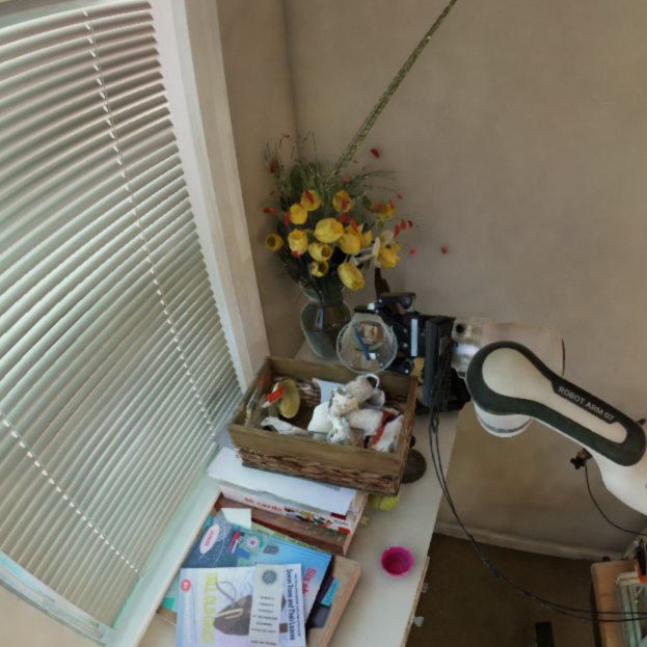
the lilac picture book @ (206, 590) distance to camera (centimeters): 68
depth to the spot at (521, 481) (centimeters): 147
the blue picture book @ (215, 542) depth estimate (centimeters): 76
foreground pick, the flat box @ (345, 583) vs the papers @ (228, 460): flat box
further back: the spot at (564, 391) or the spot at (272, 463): spot at (272, 463)
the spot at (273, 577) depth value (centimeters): 70
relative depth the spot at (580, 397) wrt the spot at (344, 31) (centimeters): -34
